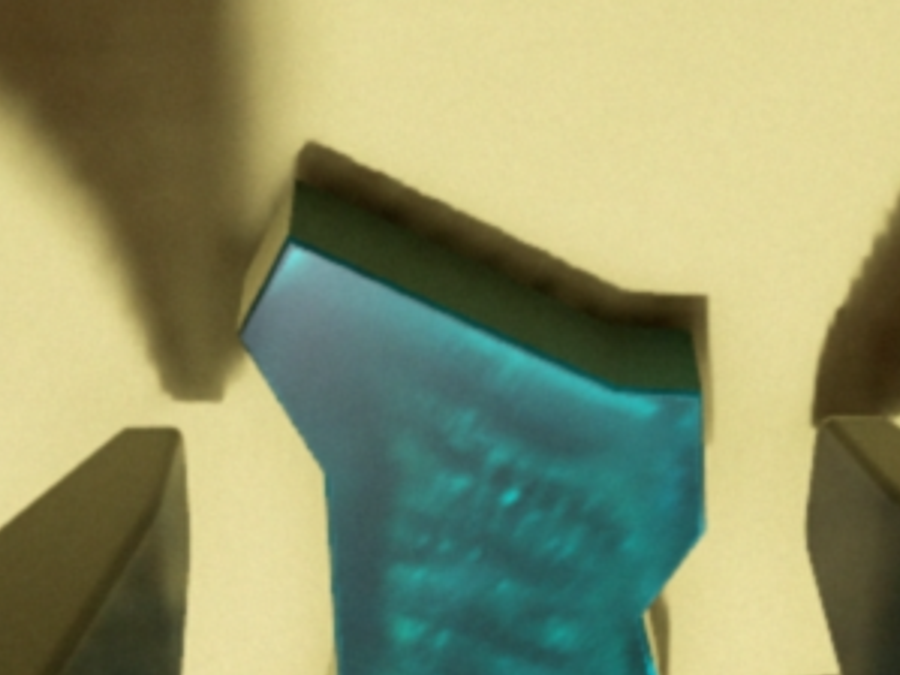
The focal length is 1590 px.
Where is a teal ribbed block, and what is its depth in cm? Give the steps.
Location: (416, 402)
Endpoints: (325, 501), (703, 501)
Apparent size = 703 - 325 = 378 px
Real size ≈ 2.7 cm
Distance = focal length × real size / apparent size = 1590 × 2.7 / 378 = 11.4 cm
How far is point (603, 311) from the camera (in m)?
0.111
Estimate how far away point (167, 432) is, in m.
0.106
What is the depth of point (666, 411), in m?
0.107
